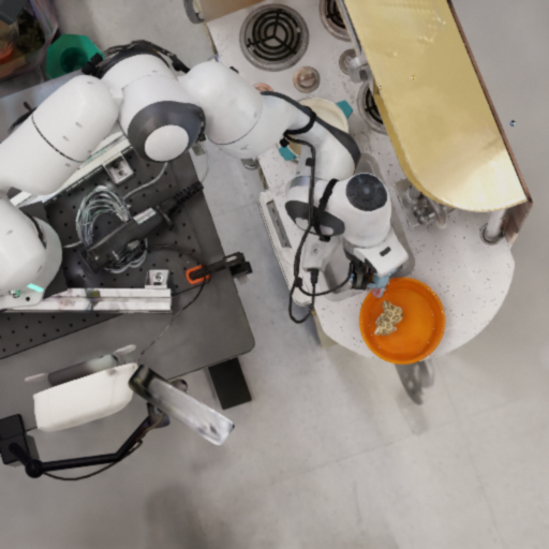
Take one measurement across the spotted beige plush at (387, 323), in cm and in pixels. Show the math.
True size ≈ 6.0 cm
Endpoints: (383, 335), (394, 305)
Size in the image = √((394 − 383)² + (335 − 305)²) = 32 px
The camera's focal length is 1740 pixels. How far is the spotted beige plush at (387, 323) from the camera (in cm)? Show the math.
Distance from the camera = focal length × true size / size in the image = 1740 × 6.0 / 32 = 326.2 cm
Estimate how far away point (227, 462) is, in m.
3.83
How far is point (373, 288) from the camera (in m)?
3.21
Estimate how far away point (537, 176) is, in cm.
389.4
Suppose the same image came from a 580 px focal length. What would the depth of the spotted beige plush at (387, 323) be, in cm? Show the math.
Distance from the camera = focal length × true size / size in the image = 580 × 6.0 / 32 = 108.8 cm
